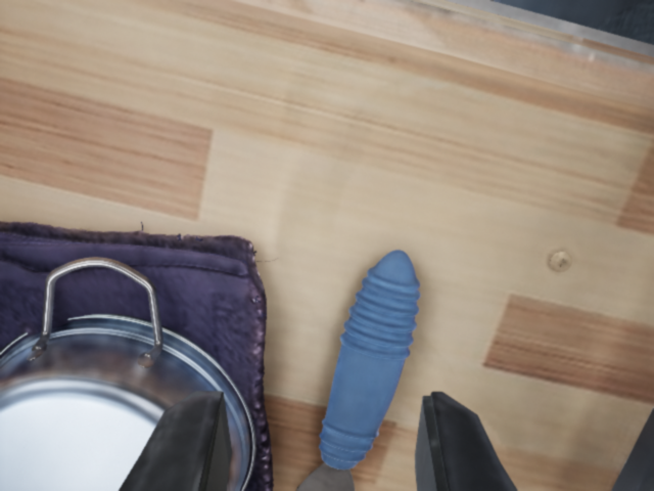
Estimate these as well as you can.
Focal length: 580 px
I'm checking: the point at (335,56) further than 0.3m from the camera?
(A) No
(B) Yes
(A) No
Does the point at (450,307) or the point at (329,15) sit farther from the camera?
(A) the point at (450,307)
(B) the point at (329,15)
(A) the point at (450,307)
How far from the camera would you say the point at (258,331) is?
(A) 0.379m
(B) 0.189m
(B) 0.189m
